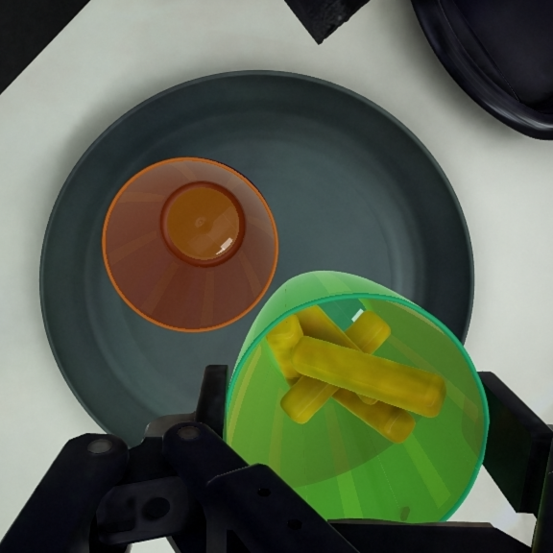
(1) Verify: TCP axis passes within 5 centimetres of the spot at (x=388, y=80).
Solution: nope
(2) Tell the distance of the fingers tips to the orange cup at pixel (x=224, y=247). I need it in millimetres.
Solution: 159 millimetres
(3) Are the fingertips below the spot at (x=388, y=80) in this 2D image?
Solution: yep
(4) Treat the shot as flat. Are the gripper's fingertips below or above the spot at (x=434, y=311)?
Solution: below
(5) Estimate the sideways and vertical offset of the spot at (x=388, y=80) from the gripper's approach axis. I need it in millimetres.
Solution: right: 52 millimetres, up: 106 millimetres
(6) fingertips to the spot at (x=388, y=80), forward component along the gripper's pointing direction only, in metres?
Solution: 0.183 metres
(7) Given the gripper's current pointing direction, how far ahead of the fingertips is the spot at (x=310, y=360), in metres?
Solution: 0.010 metres
